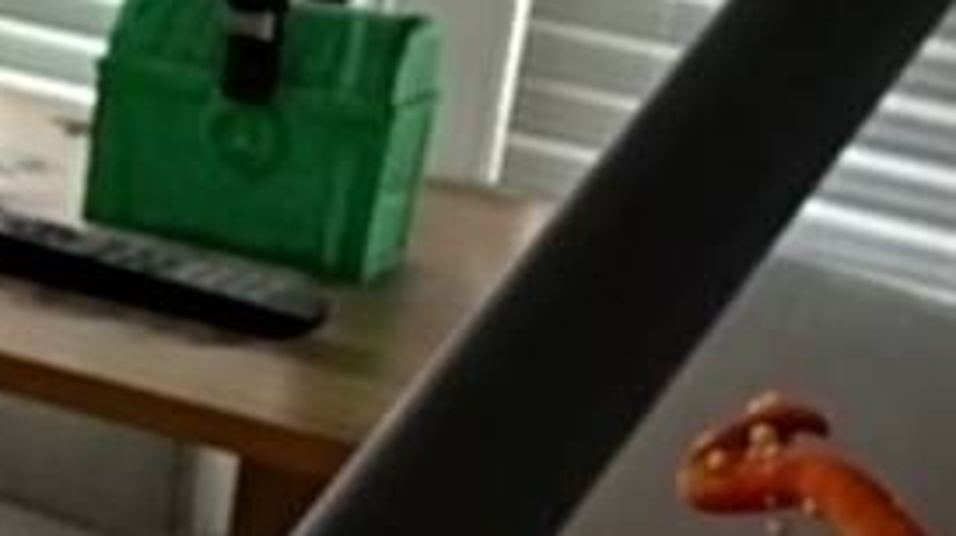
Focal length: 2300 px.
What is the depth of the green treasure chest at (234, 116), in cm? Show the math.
True size ≈ 14.6 cm
Edges: (94, 86), (426, 157)
Size in pixels = √((426 − 94)² + (157 − 86)²) = 340 px
Depth = focal length × true size / size in pixels = 2300 × 14.6 / 340 = 98.8 cm
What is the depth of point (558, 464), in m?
0.326
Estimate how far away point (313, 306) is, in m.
0.823
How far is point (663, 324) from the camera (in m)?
0.336
